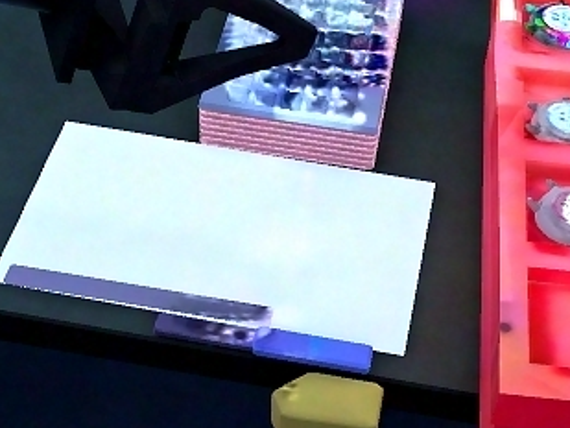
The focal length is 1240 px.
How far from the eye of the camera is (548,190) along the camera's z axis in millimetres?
728

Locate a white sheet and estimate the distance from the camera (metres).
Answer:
[347, 261], 0.779 metres

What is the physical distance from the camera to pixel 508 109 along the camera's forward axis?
0.760 m

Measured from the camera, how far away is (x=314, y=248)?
30.95 inches

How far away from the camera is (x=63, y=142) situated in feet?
2.774

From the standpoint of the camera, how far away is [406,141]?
0.863 metres

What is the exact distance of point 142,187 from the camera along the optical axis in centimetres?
81.9

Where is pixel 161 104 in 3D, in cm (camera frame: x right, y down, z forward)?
(-4.9, -4.3, 50.3)

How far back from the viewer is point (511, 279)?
664 millimetres

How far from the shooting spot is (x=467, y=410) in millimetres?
723

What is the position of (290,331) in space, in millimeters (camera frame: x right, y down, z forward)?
(3, 70, 731)

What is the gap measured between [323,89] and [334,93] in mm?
11
